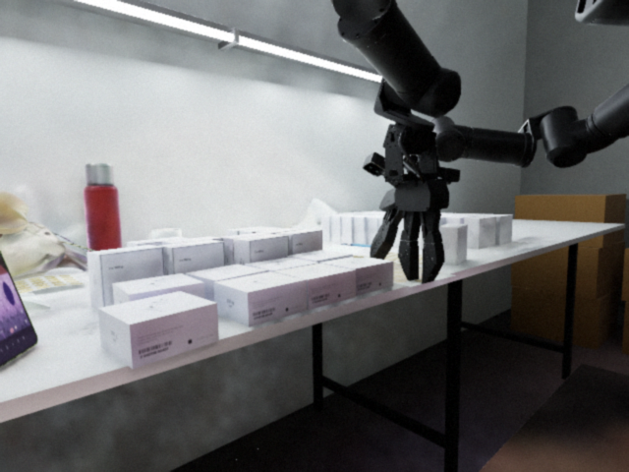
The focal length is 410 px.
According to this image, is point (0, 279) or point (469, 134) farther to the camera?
point (469, 134)

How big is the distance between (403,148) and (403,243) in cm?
18.8

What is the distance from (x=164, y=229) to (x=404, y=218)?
2.648 ft

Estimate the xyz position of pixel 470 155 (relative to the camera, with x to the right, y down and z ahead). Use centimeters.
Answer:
(36.1, -18.6, 94.1)

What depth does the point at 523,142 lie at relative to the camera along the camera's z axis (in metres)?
0.918

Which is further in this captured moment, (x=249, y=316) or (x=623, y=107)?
(x=623, y=107)

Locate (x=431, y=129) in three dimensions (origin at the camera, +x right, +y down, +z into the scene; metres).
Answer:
(0.200, -0.182, 0.692)

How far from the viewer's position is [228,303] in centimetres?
56.2

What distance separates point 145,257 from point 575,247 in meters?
1.975

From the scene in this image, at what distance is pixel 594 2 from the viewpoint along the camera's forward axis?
386 millimetres

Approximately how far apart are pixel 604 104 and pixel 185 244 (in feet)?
2.863

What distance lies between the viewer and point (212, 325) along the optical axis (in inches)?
18.73

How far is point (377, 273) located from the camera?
707 mm

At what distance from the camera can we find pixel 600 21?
15.60 inches

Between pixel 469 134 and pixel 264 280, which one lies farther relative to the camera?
pixel 469 134

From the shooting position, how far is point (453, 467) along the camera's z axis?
50.23 inches

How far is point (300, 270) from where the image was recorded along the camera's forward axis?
2.171 ft
